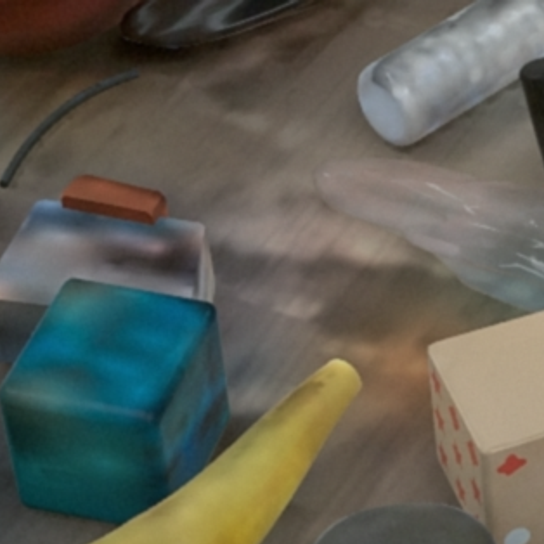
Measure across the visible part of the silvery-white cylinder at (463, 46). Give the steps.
Actual size ~ 3.3 cm
Opposite edges: (447, 19), (492, 93)
Apparent size = sqrt((492 - 447)**2 + (93 - 19)**2) = 87 px
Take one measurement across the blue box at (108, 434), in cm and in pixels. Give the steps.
Actual size ~ 7.8 cm
Opposite edges: (93, 519), (135, 289)
Apparent size = sqrt((135 - 93)**2 + (519 - 289)**2) = 234 px
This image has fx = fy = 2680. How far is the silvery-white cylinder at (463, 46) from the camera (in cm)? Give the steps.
Depth = focal length * actual size / apparent size = 2680 * 3.3 / 87 = 101.7 cm
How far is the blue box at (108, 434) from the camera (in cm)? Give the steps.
Depth = focal length * actual size / apparent size = 2680 * 7.8 / 234 = 89.3 cm
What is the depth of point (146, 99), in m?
1.064
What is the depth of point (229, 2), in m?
1.077
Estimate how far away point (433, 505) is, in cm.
85.1
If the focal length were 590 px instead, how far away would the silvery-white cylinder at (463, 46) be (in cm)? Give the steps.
Depth = focal length * actual size / apparent size = 590 * 3.3 / 87 = 22.4 cm
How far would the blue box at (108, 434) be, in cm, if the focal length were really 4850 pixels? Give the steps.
Depth = focal length * actual size / apparent size = 4850 * 7.8 / 234 = 161.7 cm
